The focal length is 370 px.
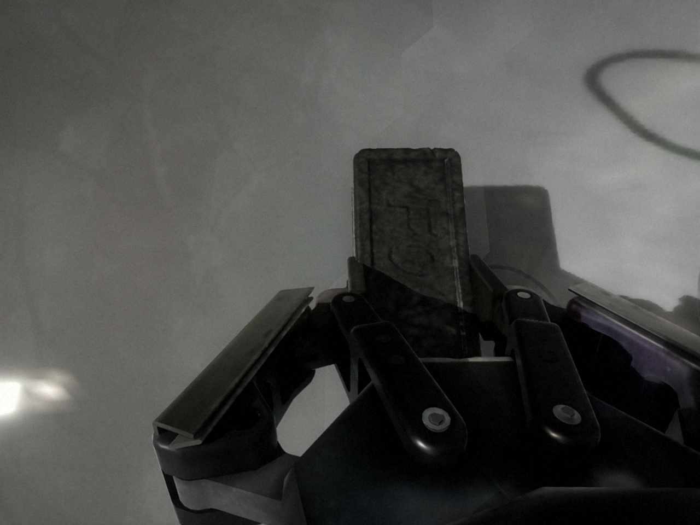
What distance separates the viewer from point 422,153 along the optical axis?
0.559 feet

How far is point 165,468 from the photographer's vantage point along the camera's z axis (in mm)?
73

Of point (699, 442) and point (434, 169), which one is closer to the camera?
point (699, 442)

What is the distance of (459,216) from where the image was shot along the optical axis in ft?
0.533

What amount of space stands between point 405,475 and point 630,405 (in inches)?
3.12

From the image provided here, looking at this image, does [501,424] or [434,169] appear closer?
[501,424]

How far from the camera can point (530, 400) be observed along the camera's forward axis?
0.250ft

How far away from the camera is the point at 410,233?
0.530 feet

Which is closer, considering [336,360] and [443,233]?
[336,360]

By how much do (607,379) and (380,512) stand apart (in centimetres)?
9.6

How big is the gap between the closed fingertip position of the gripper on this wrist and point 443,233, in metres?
0.023

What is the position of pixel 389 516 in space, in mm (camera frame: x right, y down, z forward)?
(6, 42, 61)

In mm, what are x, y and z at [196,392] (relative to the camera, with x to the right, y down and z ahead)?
(-33, 28, 79)

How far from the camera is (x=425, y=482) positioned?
0.066m

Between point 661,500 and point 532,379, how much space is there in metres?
0.045

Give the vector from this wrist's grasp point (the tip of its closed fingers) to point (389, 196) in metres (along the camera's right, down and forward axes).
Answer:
(-0.010, -0.034, -0.004)

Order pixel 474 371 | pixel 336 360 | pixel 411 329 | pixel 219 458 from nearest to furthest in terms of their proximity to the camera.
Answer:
pixel 219 458 → pixel 474 371 → pixel 336 360 → pixel 411 329

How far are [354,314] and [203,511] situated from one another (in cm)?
6.0

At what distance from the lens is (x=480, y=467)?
6.8 centimetres

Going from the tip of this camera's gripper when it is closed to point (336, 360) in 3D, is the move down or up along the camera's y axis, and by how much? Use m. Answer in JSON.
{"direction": "down", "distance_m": 0.029}

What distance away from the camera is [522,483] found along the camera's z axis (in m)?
0.065

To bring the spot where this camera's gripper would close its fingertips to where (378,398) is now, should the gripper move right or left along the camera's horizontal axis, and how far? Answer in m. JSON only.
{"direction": "left", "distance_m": 0.021}

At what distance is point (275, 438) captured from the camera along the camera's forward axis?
0.079 m

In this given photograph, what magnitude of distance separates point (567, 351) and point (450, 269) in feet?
0.233

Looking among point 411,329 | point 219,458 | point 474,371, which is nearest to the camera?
point 219,458

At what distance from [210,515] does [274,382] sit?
0.106ft

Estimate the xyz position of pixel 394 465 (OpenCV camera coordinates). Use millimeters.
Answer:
(8, 38, 69)
